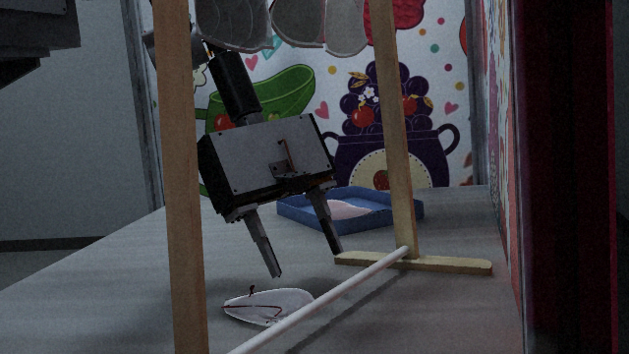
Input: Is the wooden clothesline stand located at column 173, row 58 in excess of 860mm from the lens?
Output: No
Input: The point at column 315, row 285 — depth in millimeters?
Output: 870mm
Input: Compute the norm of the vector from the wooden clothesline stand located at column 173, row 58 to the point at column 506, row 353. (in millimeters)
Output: 395mm
